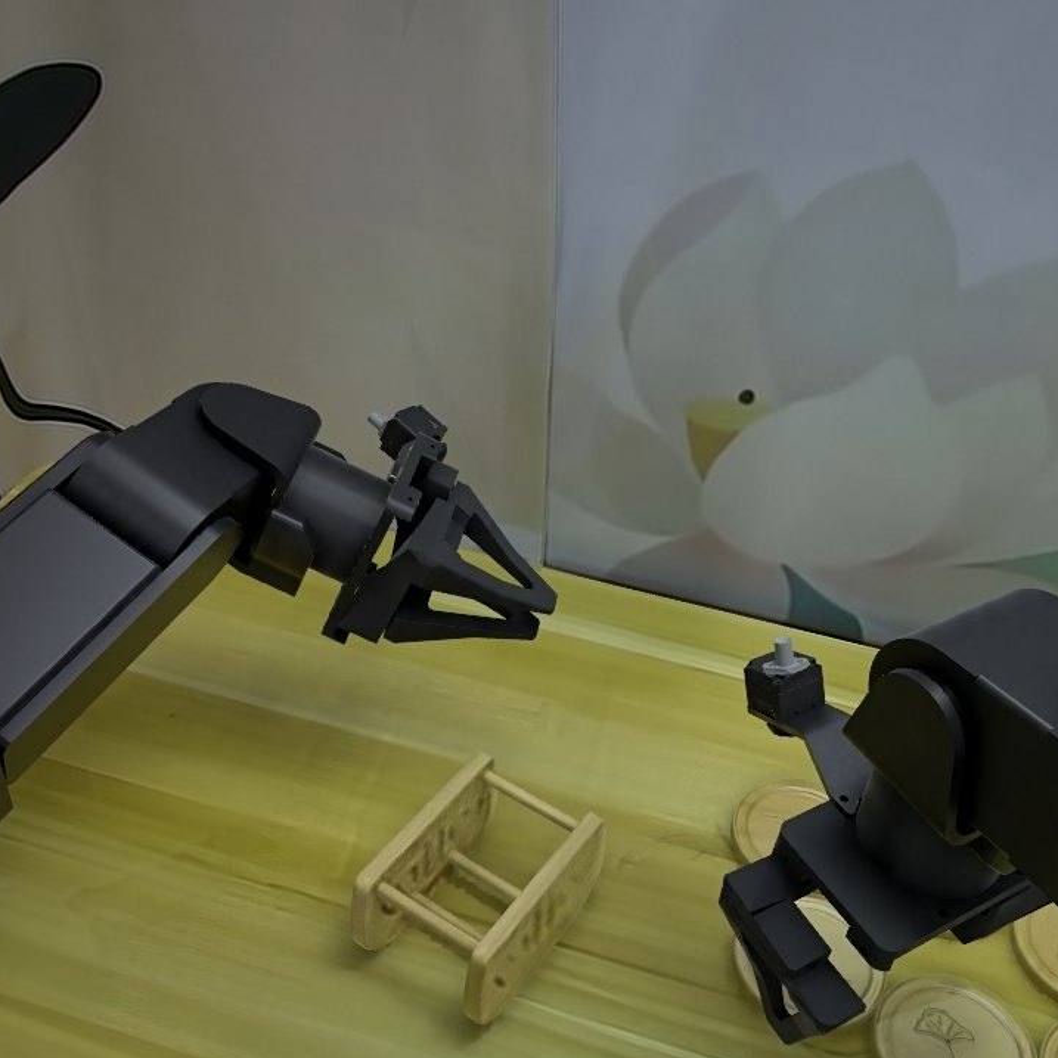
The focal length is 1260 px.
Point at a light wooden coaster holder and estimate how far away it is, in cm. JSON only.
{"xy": [384, 896], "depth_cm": 59.6}
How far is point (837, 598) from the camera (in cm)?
83.4
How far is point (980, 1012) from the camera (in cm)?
62.3
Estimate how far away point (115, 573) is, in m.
0.53
